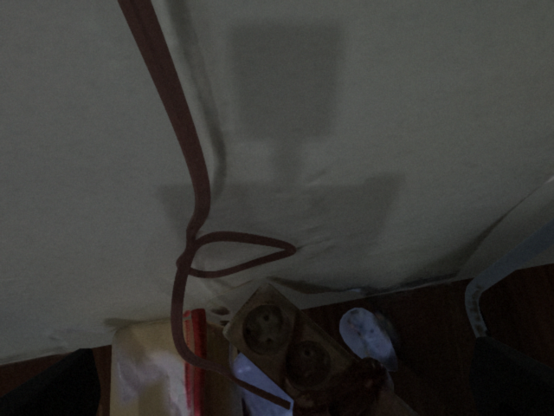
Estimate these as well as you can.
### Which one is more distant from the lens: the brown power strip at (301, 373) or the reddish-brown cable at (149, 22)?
The brown power strip

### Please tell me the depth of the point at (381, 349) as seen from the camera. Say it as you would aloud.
Forty-nine centimetres

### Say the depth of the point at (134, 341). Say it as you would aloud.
Fifty-two centimetres

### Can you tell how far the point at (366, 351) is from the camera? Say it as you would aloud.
Forty-nine centimetres

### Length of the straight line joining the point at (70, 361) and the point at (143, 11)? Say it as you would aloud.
Eight centimetres

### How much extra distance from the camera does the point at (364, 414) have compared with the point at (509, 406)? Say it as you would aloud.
Thirty-two centimetres

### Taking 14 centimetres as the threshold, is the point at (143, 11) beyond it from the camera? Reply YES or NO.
NO

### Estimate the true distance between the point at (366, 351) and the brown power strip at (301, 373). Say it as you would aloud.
Nine centimetres

